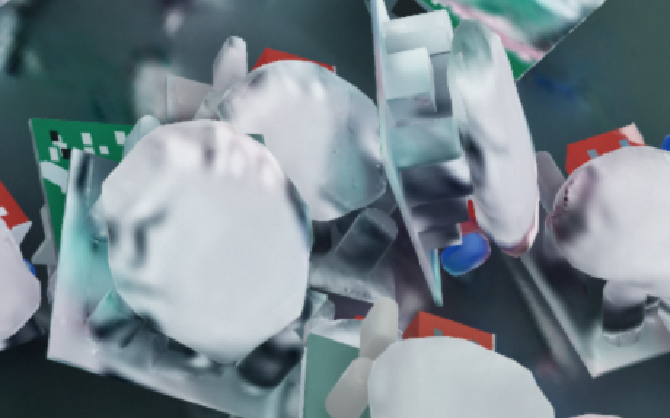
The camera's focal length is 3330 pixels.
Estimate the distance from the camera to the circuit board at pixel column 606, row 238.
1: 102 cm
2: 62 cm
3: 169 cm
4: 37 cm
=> 2: 62 cm
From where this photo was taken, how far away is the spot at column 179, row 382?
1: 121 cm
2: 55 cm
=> 2: 55 cm
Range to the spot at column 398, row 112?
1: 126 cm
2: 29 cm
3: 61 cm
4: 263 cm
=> 3: 61 cm
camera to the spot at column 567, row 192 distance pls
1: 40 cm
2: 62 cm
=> 2: 62 cm
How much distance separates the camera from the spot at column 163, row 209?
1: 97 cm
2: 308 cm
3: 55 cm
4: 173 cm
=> 3: 55 cm
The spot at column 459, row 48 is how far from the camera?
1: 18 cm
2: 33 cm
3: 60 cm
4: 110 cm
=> 3: 60 cm
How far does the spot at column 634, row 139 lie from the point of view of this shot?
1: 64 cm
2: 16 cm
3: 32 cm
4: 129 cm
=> 1: 64 cm
